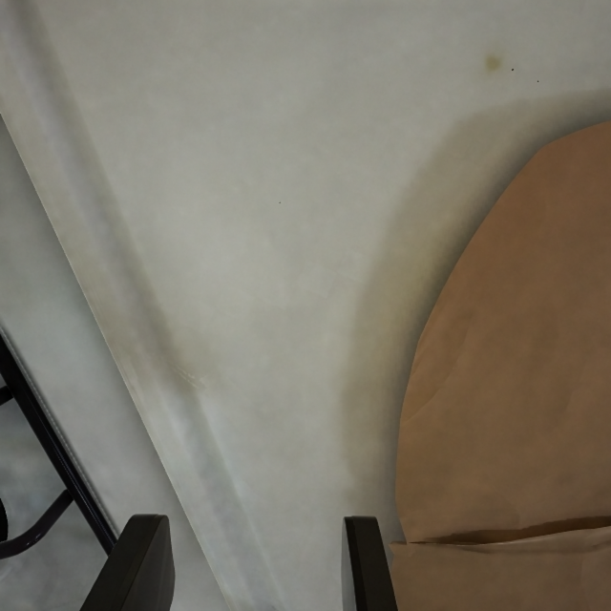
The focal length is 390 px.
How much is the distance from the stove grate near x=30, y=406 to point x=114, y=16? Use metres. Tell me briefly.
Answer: Just about 0.15 m.
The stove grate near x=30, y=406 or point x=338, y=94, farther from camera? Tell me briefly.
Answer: The stove grate near x=30, y=406.
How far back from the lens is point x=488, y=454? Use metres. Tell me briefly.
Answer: 0.11 m.
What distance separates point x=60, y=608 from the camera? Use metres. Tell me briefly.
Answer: Estimated at 0.23 m.
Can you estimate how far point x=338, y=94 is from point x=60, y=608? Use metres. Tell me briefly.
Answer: Around 0.31 m.
